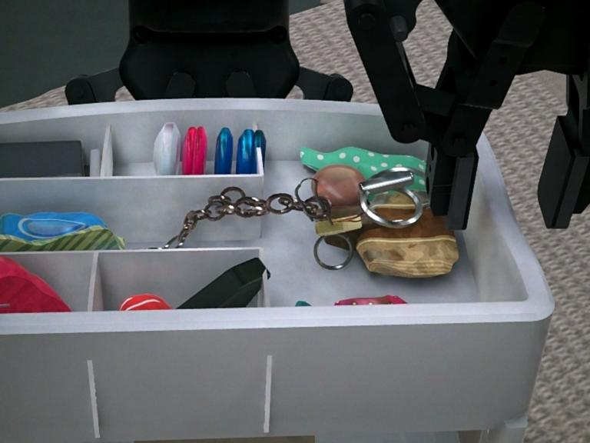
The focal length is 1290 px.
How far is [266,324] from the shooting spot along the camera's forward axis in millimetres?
400

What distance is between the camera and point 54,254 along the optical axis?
44.1cm

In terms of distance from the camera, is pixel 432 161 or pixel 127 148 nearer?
pixel 432 161

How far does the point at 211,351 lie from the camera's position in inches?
16.00

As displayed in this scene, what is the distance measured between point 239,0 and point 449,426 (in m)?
0.223

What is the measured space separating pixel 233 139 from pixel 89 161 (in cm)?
6.0

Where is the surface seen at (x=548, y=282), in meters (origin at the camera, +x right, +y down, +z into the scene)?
(0.149, 0.036, 0.759)

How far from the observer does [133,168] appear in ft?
1.748

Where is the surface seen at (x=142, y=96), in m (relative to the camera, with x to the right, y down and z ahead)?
(-0.071, -0.058, 0.599)

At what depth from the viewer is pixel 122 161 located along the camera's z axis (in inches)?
21.04

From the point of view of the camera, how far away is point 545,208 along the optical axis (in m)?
0.471

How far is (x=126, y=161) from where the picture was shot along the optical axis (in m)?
0.535

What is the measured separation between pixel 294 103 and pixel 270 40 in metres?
0.079

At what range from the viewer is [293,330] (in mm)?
402

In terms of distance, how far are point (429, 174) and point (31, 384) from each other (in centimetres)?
15.5

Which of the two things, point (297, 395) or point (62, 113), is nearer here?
point (297, 395)

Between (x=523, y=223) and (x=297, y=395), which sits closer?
(x=297, y=395)
